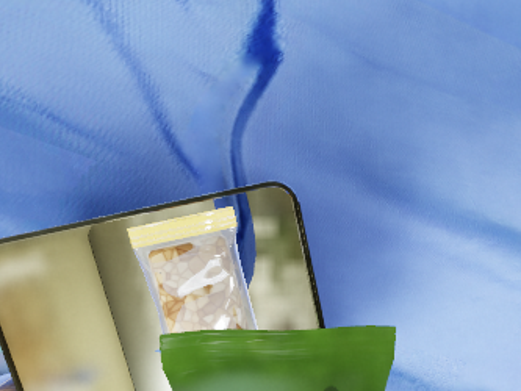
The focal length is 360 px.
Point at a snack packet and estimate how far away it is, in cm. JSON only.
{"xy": [190, 301], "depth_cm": 20.2}
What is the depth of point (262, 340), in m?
0.098
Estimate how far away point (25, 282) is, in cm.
15.8
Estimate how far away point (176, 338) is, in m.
0.095
